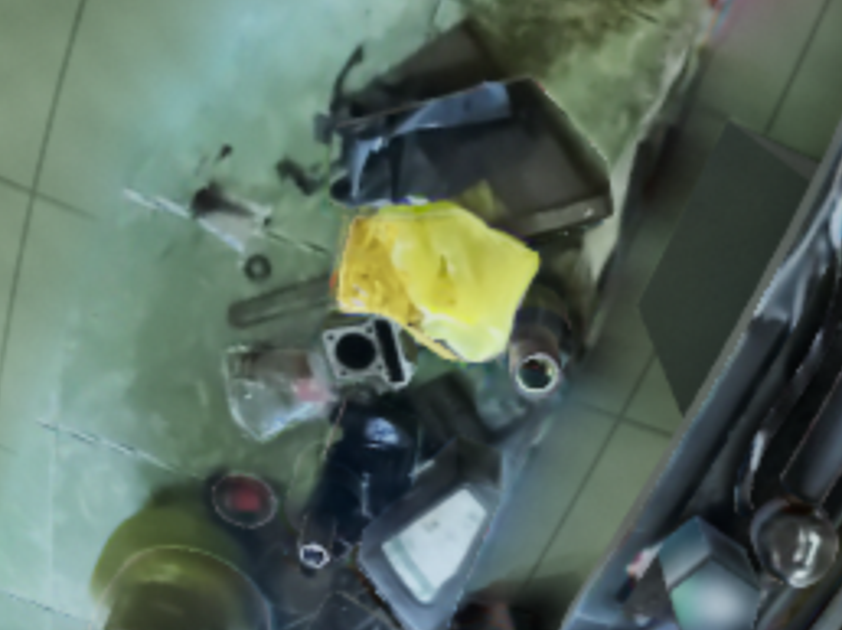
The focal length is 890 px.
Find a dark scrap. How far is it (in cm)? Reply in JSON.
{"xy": [406, 164], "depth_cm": 94.5}
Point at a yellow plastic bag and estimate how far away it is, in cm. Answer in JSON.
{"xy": [425, 259], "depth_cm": 95.5}
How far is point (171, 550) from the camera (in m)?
1.181
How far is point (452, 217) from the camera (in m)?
0.951
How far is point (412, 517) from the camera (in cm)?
104.5
